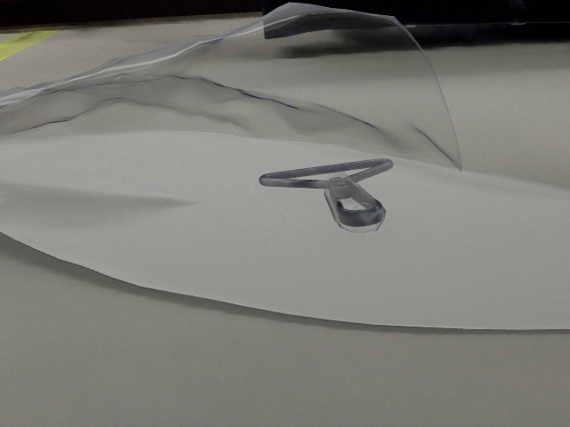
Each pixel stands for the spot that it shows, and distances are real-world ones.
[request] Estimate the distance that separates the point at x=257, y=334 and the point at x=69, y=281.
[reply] Approx. 65 mm
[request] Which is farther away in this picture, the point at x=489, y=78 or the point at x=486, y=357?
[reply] The point at x=489, y=78
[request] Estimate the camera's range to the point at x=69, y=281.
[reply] Approx. 234 mm
